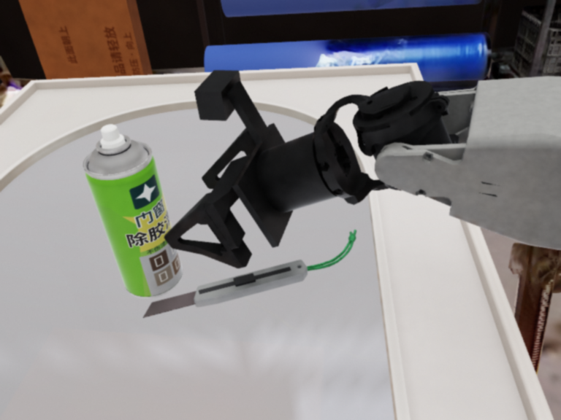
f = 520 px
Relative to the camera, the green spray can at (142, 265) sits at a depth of 0.52 m.
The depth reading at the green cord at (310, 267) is 0.56 m.
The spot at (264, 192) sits 0.43 m from the camera.
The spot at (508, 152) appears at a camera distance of 0.32 m.
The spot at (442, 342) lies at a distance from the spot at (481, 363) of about 0.04 m.
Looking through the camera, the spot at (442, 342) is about 0.48 m away.
